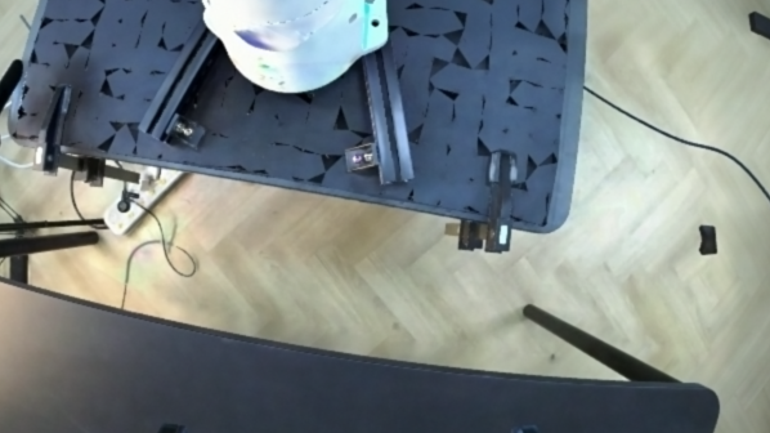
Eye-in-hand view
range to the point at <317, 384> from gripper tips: 15.3 in
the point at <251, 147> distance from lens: 19.3 in
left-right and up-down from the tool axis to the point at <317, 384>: Left: 1.5 in, then down: 7.9 in
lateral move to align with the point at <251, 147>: Left: 4.1 in
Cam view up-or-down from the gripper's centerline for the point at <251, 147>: Up
